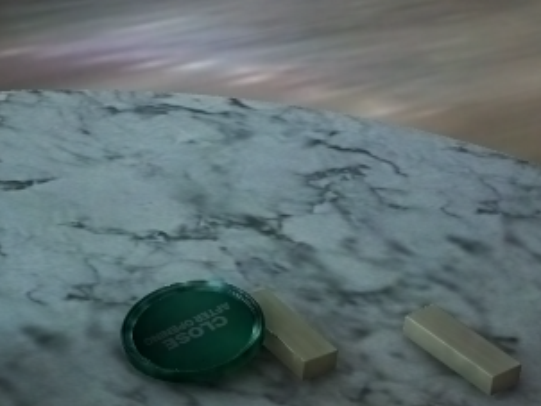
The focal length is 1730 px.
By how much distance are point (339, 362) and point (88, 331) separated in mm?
152

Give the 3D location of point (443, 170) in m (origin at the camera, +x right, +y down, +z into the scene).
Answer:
(0.123, -0.023, 1.238)

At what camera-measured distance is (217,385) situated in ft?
3.289

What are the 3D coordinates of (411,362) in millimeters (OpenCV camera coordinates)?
(84, 96, 1037)

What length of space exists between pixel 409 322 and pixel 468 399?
0.067 metres

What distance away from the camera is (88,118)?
126.5 centimetres

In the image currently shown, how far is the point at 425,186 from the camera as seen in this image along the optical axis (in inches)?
47.90

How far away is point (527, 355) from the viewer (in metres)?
1.052

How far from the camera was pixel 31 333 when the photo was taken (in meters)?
1.032

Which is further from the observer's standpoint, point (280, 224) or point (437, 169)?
point (437, 169)

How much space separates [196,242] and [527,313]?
0.219m

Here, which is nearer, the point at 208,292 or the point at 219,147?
the point at 208,292

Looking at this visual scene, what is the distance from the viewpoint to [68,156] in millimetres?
1216

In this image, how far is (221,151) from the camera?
1.239 meters

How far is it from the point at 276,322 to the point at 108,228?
0.531 ft

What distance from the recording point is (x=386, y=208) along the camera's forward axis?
118.8cm

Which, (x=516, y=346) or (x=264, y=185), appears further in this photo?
(x=264, y=185)
